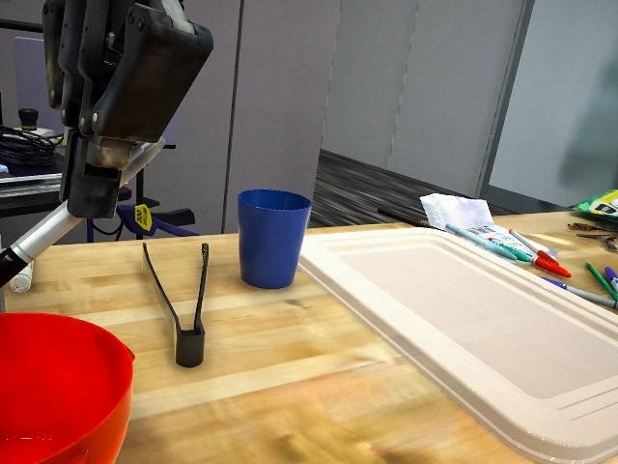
**Question:** Depth reading at the packet seen at <609, 202>?
**Answer:** around 108.9 centimeters

**Question:** Depth reading at the plastic lid seen at <515, 347>?
**Answer:** around 49.7 centimeters

**Question:** Depth reading at the blue cup seen at <281, 232>?
**Answer:** around 53.8 centimeters

**Question:** Depth reading at the spot at <430, 385>?
**Answer:** around 43.5 centimeters

